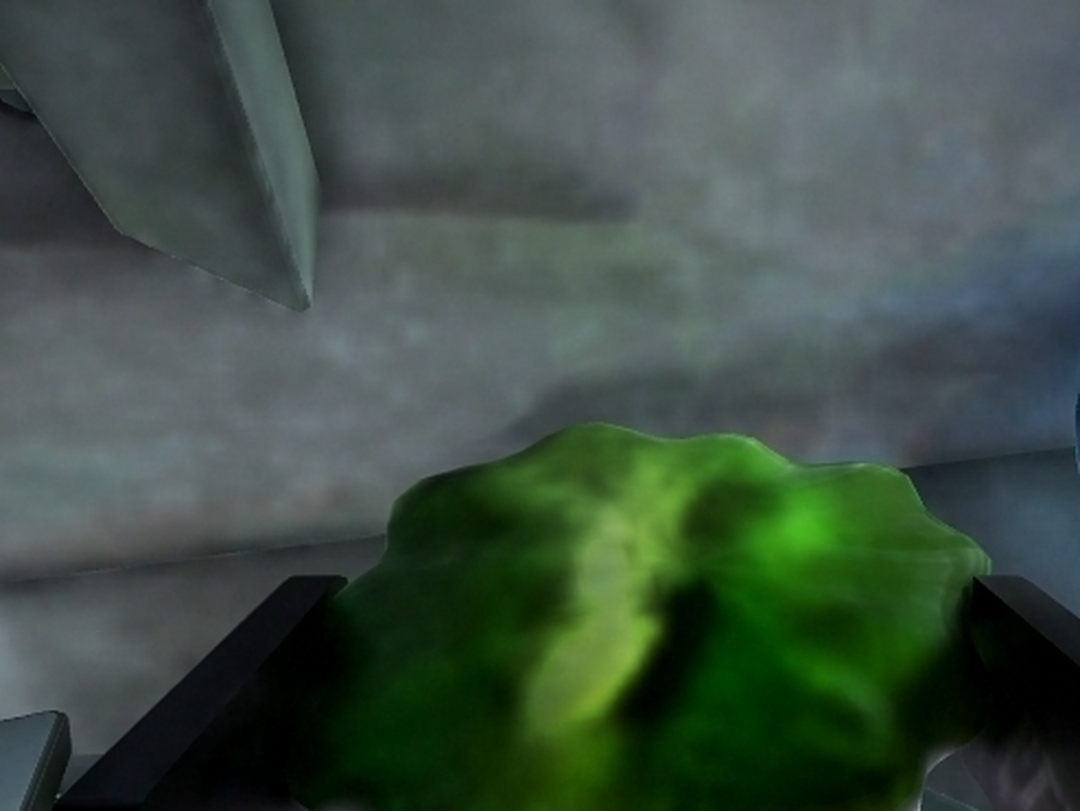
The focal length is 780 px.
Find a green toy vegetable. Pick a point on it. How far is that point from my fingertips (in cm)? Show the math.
Where the fingertips would meet: at (652, 632), depth ≈ 9.3 cm
Green toy vegetable: at (768, 694), depth ≈ 6.8 cm
Forward = object depth - fingertip depth = 6.8 - 9.3 = -2.5 cm
Right of the fingertips ≈ 0.9 cm
Down from the fingertips ≈ -0.3 cm
Total distance = sqrt(forward^2 + right^2 + down^2) = sqrt((-2.5)^2 + 0.9^2 + (-0.3)^2) = 2.7 cm
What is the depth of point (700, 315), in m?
0.108
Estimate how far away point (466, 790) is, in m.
0.066
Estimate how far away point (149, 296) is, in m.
0.089
